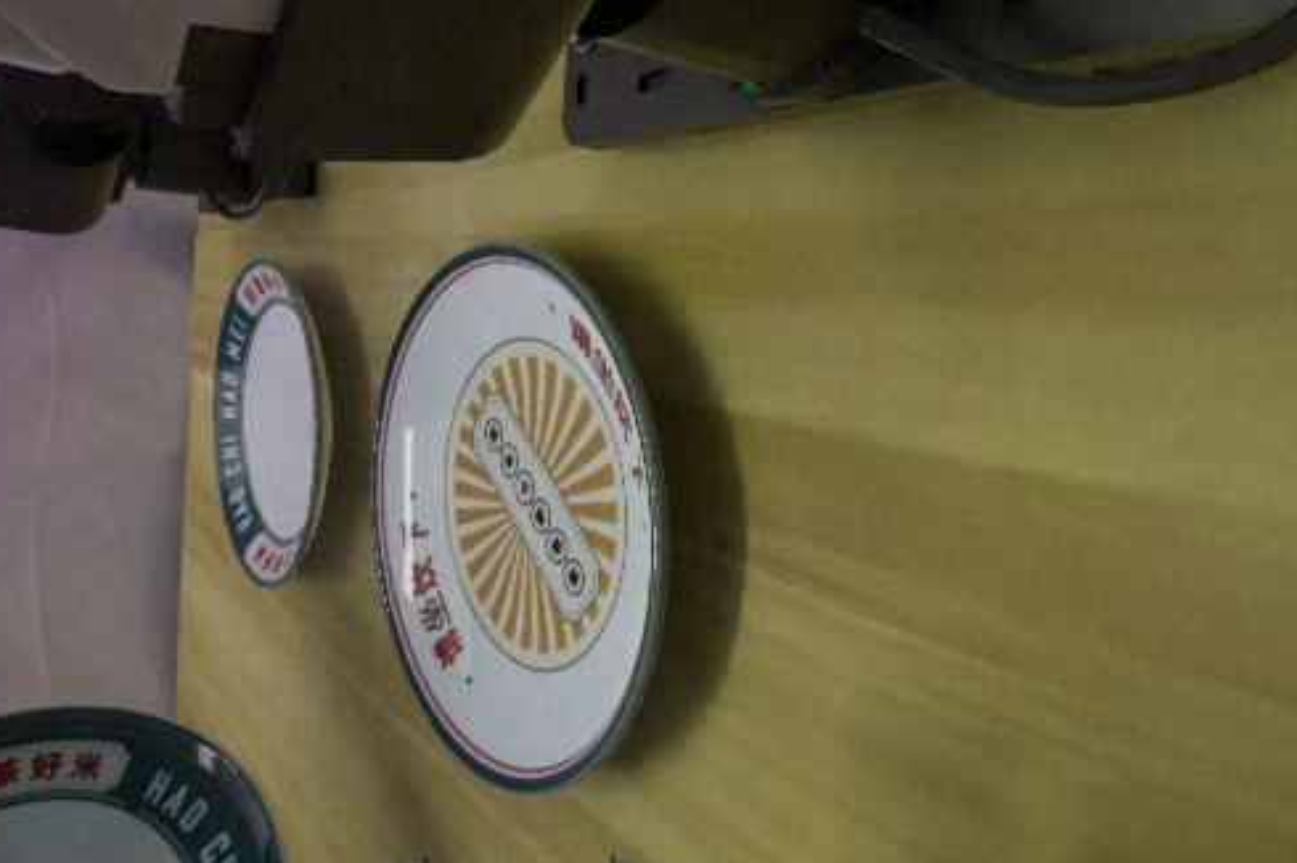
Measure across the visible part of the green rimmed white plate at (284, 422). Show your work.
Real span ≈ 18.1 cm
Edges: (272, 260), (272, 589)
Apparent span = 589 - 260 = 329 px
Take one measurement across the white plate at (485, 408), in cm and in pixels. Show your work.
Real span ≈ 18.1 cm
Edges: (520, 244), (520, 796)
Apparent span = 796 - 244 = 552 px
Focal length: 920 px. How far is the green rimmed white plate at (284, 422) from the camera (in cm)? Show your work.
Distance = focal length × real span / apparent span = 920 × 18.1 / 329 = 50.6 cm
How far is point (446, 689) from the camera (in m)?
0.354
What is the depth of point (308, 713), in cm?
53.3
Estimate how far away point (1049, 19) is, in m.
0.171
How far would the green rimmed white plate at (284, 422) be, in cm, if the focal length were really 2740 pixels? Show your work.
Distance = focal length × real span / apparent span = 2740 × 18.1 / 329 = 150.7 cm
